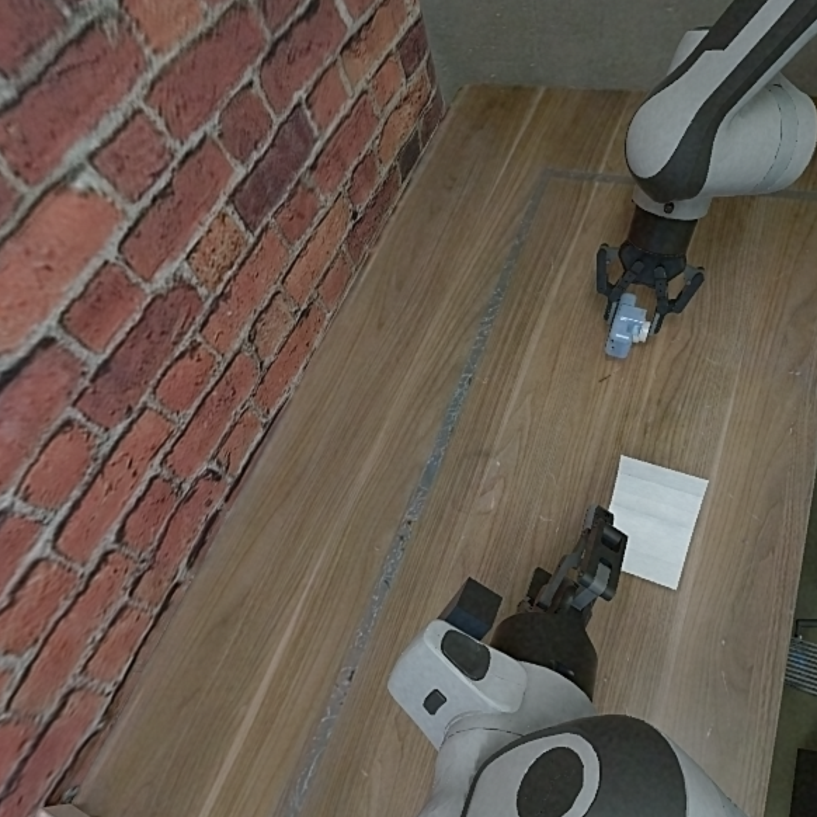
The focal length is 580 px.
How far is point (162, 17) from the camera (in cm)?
59.7
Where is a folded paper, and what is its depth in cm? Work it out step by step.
Pixel: (674, 496)
Edges: (633, 573), (665, 467)
Span in the image = sqrt((665 - 633)^2 + (573 - 467)^2) = 111 px
Physical span: about 13.1 cm
Depth = focal length * physical span / span in the image = 580 * 13.1 / 111 = 68.5 cm
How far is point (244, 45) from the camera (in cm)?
68.6
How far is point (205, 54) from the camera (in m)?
0.646
